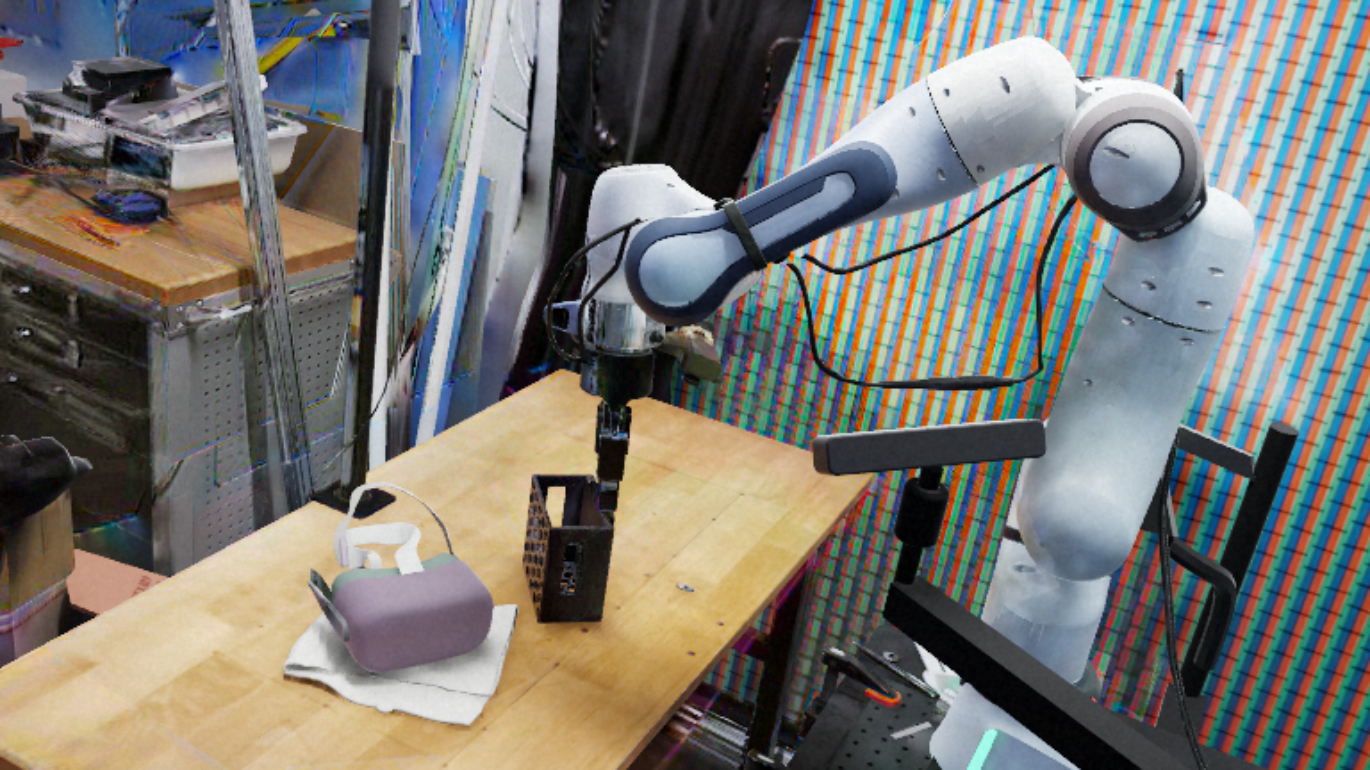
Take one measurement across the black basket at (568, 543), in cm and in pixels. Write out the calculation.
Real size: about 19.0 cm
Edges: (559, 623), (576, 474)
Size in pixels = sqrt((576 - 559)^2 + (623 - 474)^2) = 150 px
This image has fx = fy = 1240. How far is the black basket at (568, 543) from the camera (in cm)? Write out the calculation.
Distance from the camera = focal length * real size / size in pixels = 1240 * 19.0 / 150 = 157.1 cm
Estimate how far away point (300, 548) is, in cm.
157.2
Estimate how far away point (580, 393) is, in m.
2.143
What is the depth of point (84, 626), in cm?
136.7
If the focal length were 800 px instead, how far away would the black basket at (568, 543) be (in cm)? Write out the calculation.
Distance from the camera = focal length * real size / size in pixels = 800 * 19.0 / 150 = 101.3 cm
